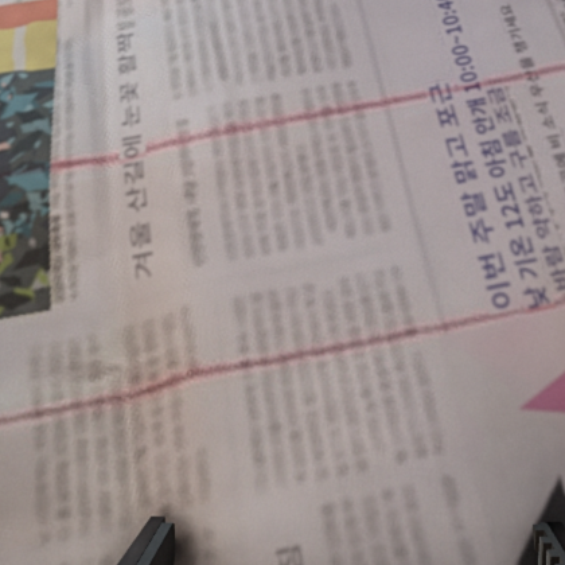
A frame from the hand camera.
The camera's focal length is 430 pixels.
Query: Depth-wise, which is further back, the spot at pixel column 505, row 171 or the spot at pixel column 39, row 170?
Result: The spot at pixel column 39, row 170.
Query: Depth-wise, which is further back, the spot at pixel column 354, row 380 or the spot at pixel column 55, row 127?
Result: The spot at pixel column 55, row 127.
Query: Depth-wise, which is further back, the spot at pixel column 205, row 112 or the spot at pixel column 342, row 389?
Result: The spot at pixel column 205, row 112.
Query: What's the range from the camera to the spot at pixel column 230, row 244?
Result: About 0.136 m.
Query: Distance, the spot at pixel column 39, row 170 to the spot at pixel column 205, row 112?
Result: About 0.056 m.
